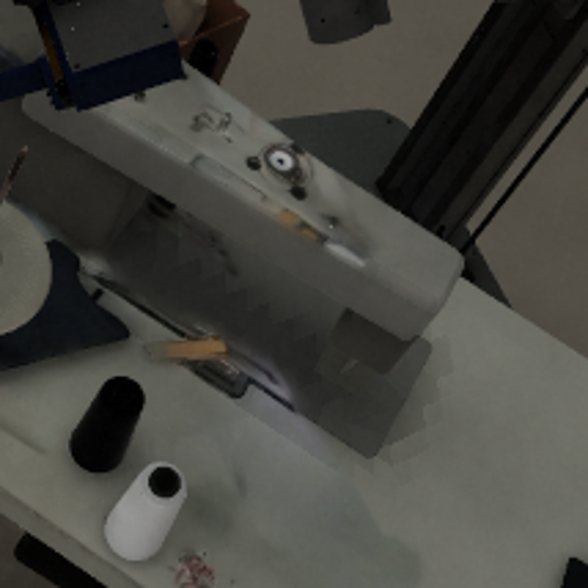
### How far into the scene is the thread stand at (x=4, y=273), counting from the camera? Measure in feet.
3.2 feet.

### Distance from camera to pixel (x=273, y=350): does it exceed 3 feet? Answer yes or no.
Yes.

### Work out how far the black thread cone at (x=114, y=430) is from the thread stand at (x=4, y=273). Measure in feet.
0.8 feet.

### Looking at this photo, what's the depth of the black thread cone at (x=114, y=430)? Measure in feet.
3.8 feet.

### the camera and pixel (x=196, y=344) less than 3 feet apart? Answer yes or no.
No.

